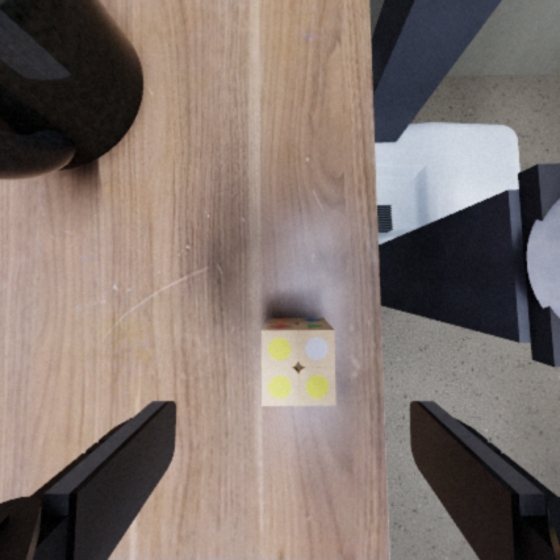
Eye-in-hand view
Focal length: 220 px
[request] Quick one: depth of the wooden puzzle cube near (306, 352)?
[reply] 14.8 cm
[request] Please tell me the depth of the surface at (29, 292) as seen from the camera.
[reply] 21.4 cm
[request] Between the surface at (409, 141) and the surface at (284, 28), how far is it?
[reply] 65.3 cm
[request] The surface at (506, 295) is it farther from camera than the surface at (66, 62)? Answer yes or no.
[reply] yes
